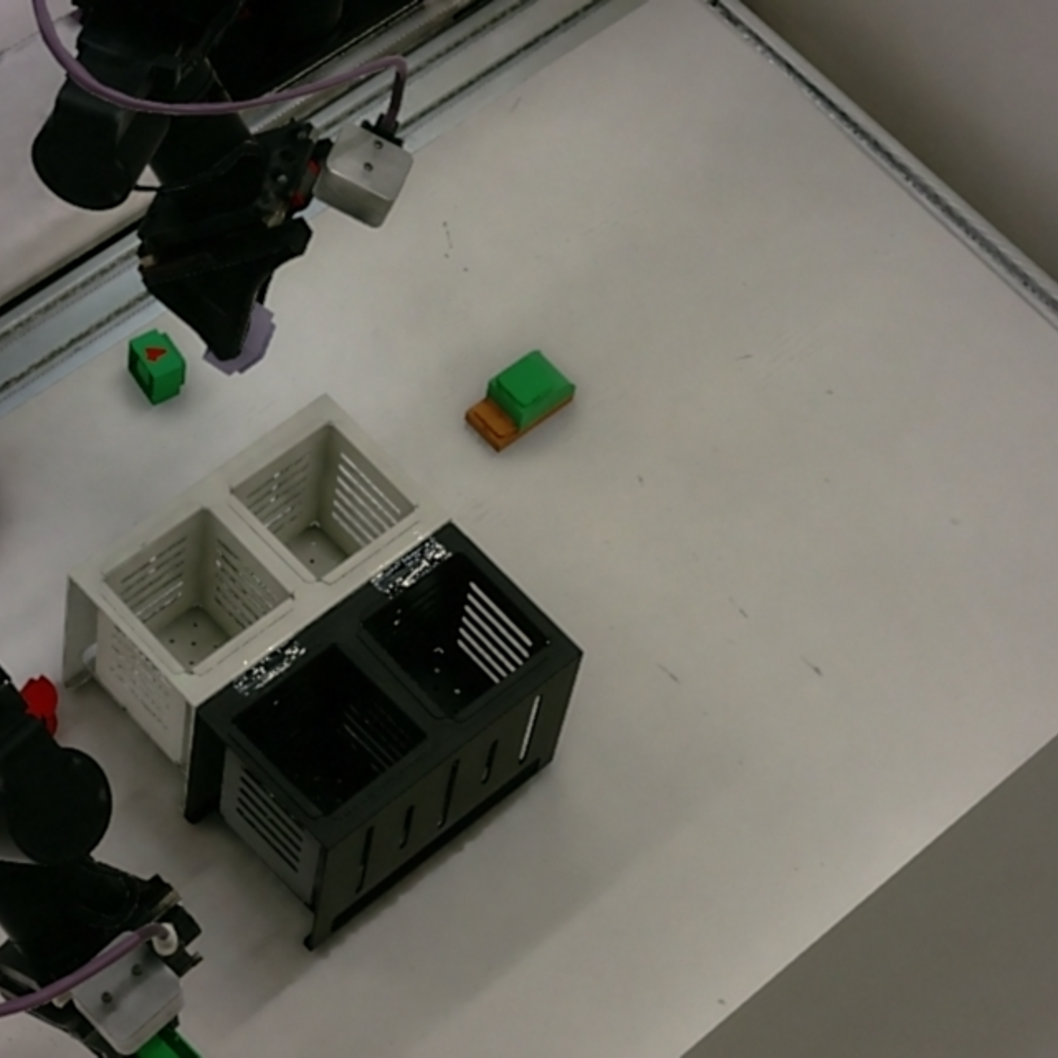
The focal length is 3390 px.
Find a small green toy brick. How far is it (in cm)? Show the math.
Location: (164, 376)
Edge pixels: (137, 335), (176, 394)
Size in the image = sqrt((176 - 137)^2 + (394 - 335)^2) = 71 px
True size: about 4.4 cm
Depth = focal length * true size / size in the image = 3390 * 4.4 / 71 = 210.1 cm
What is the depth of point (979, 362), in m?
2.154
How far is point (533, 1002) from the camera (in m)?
1.890
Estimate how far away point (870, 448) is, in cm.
211.0
